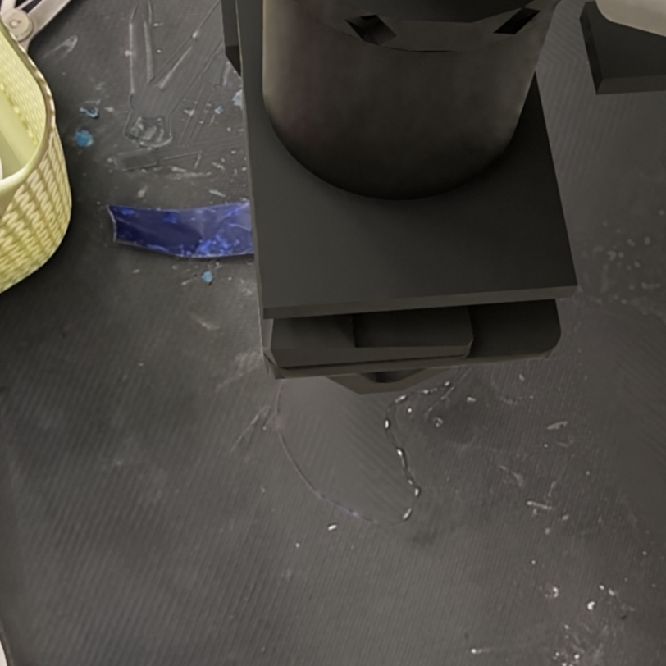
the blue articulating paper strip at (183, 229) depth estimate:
49.2 centimetres
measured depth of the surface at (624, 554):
45.8 centimetres
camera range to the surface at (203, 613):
44.9 centimetres
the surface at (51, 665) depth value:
44.2 centimetres
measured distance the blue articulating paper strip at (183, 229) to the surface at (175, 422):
7.4 centimetres
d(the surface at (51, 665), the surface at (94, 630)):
1.8 centimetres
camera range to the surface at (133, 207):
49.3 centimetres
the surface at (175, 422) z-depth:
47.0 centimetres
